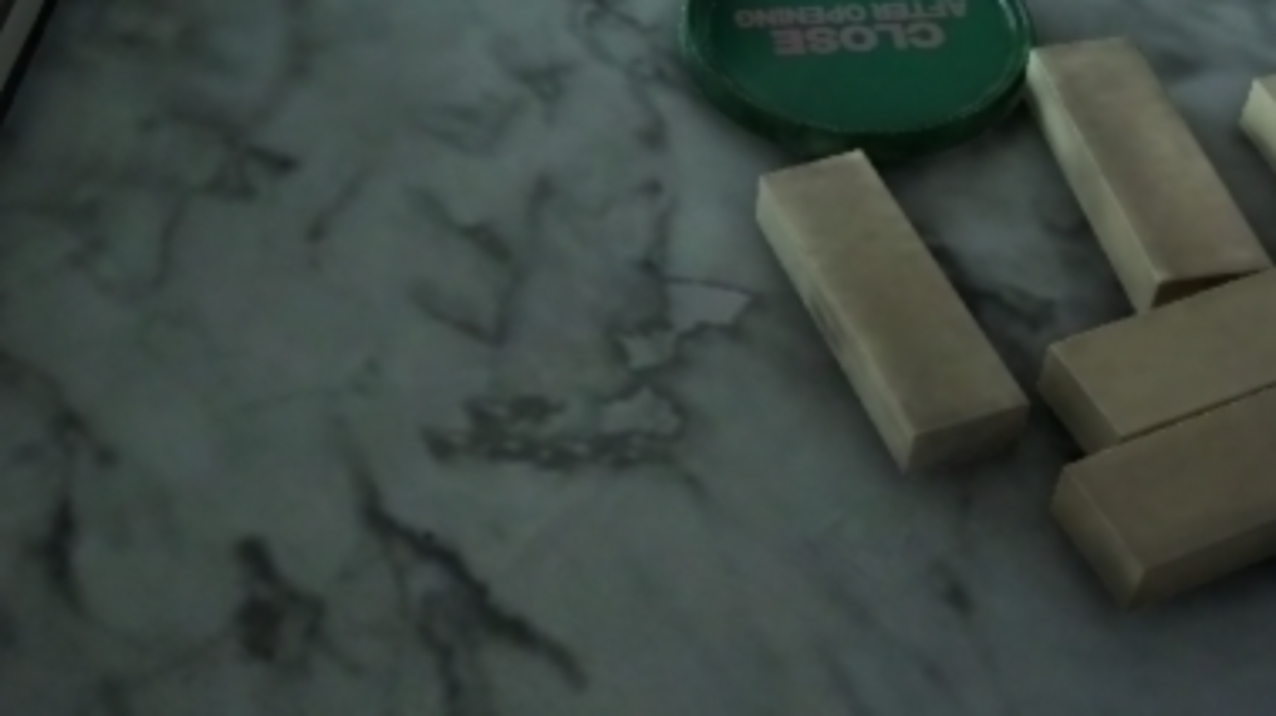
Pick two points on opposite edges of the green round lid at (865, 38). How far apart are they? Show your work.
Actual span ≈ 8.6 cm
Edges: (682, 38), (1035, 38)
Apparent span = 1035 - 682 = 353 px
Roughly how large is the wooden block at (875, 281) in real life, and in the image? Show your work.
Actual span ≈ 7.6 cm
Edges: (807, 163), (978, 459)
Apparent span = √((978 - 807)² + (459 - 163)²) = 342 px
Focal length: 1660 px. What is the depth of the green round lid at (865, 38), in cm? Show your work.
Distance = focal length × actual span / apparent span = 1660 × 8.6 / 353 = 40.4 cm
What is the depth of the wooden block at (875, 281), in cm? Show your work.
Distance = focal length × actual span / apparent span = 1660 × 7.6 / 342 = 36.9 cm
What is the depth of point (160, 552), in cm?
32.9
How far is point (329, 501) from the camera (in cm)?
33.5
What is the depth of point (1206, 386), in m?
0.32
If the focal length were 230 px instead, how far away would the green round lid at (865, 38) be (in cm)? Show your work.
Distance = focal length × actual span / apparent span = 230 × 8.6 / 353 = 5.6 cm
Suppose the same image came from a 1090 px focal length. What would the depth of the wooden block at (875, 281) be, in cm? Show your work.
Distance = focal length × actual span / apparent span = 1090 × 7.6 / 342 = 24.2 cm
